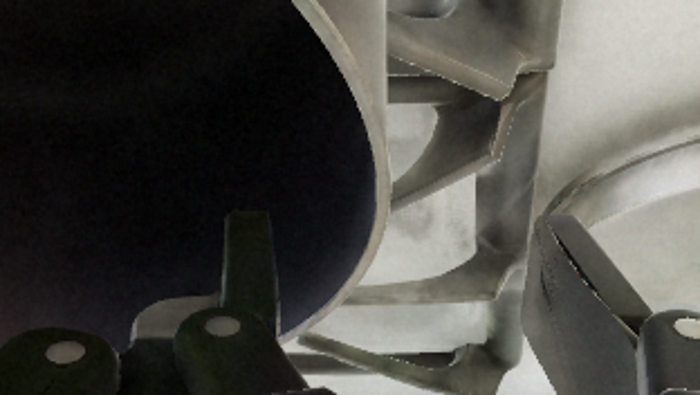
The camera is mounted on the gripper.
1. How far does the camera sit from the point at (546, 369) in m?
0.16 m
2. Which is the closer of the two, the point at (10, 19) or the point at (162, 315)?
the point at (162, 315)
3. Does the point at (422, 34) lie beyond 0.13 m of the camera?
yes
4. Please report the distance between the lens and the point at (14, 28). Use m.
0.25 m
